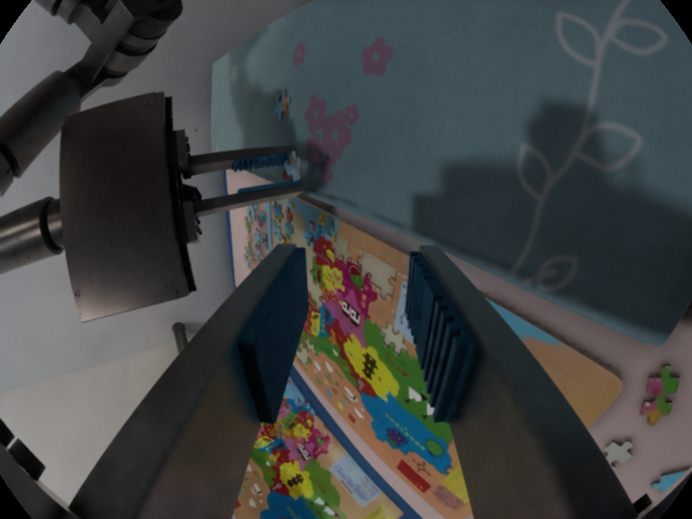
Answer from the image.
In camera coordinates, the surface at column 295, row 199 has a depth of 327 mm.
In camera coordinates, the surface at column 514, row 159 has a depth of 103 mm.
In camera coordinates, the surface at column 569, row 226 has a depth of 90 mm.
In camera coordinates, the surface at column 256, row 1 has a depth of 459 mm.
In camera coordinates, the surface at column 377, row 201 has a depth of 178 mm.
